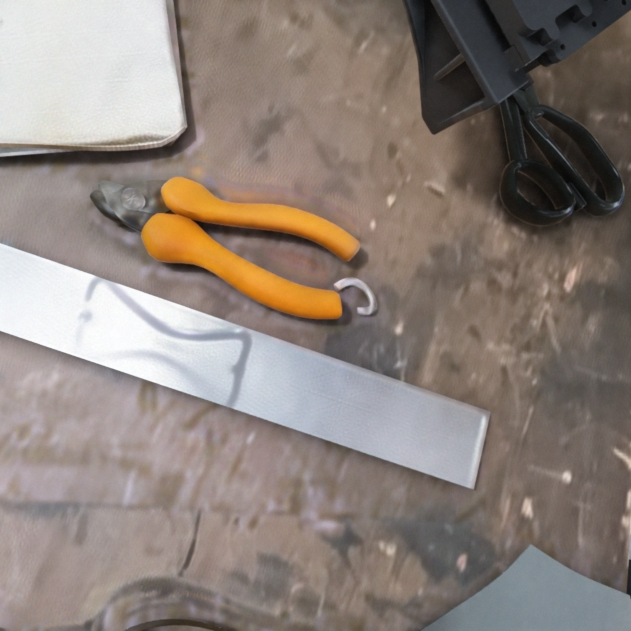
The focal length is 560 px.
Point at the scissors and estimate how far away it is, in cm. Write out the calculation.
Pixel: (559, 182)
Edges: (504, 128), (597, 216)
Size in pixels = √((597 − 504)² + (216 − 128)²) = 128 px
Actual size ≈ 8.5 cm
Distance = focal length × actual size ÷ size in pixels = 560 × 8.5 ÷ 128 = 37.2 cm
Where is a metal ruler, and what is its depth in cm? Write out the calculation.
Pixel: (291, 400)
Edges: (223, 405), (249, 329)
Size in pixels = √((249 − 223)² + (405 − 329)²) = 80 px
Actual size ≈ 4.5 cm
Distance = focal length × actual size ÷ size in pixels = 560 × 4.5 ÷ 80 = 31.5 cm
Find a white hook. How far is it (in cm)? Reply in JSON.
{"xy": [338, 284], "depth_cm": 33.2}
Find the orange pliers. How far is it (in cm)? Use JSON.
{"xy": [185, 240], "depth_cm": 30.7}
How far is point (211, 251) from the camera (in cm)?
30.8
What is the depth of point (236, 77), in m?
0.367
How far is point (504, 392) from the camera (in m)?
0.335
